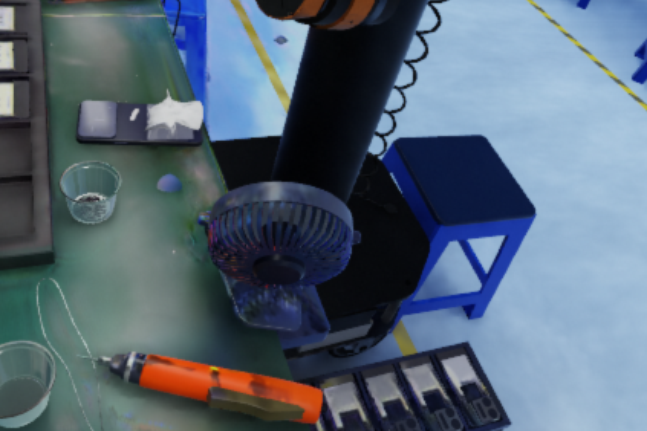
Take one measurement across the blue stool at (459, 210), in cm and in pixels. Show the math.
Physical span ≈ 44.7 cm
Edges: (457, 136), (463, 307)
Span in the image = √((463 − 457)² + (307 − 136)²) = 171 px
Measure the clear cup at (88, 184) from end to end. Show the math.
Physical span ≈ 7.3 cm
Edges: (78, 221), (96, 160)
Span in the image = √((96 − 78)² + (221 − 160)²) = 64 px
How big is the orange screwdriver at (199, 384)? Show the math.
Physical span ≈ 21.9 cm
Edges: (98, 364), (327, 410)
Span in the image = √((327 − 98)² + (410 − 364)²) = 234 px
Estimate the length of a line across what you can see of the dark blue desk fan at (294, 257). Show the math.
Physical span ≈ 15.9 cm
Edges: (225, 287), (357, 232)
Span in the image = √((357 − 225)² + (287 − 232)²) = 143 px
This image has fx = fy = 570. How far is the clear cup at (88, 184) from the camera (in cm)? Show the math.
Distance = focal length × physical span ÷ span in the image = 570 × 7.3 ÷ 64 = 65.0 cm
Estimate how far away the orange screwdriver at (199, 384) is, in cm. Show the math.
Distance = focal length × physical span ÷ span in the image = 570 × 21.9 ÷ 234 = 53.3 cm
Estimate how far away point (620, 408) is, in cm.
148.0
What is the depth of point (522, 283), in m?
1.709
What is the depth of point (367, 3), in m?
0.471
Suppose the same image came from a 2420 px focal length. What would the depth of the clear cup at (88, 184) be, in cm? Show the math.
Distance = focal length × physical span ÷ span in the image = 2420 × 7.3 ÷ 64 = 276.0 cm
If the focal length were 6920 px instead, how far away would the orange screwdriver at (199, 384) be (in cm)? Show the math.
Distance = focal length × physical span ÷ span in the image = 6920 × 21.9 ÷ 234 = 647.6 cm
